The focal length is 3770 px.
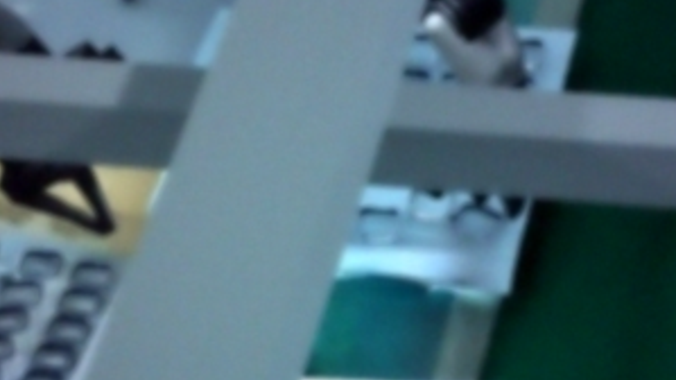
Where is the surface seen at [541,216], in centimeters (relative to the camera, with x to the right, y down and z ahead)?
(18.0, 2.3, 334.1)

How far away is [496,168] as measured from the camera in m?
1.44

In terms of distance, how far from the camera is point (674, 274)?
3.26 m

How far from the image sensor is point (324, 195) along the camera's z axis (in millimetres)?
1336

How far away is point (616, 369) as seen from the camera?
10.391 ft

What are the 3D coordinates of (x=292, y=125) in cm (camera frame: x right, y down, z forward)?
(-1.6, -2.3, 137.1)

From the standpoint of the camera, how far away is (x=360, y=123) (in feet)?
4.55

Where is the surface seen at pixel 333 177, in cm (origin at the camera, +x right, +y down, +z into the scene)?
(-0.2, -0.4, 134.6)

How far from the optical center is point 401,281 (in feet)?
10.70

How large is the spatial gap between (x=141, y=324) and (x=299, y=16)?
0.19m

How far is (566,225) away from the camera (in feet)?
10.92

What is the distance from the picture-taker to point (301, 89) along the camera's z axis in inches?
54.66

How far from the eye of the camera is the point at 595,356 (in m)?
3.18
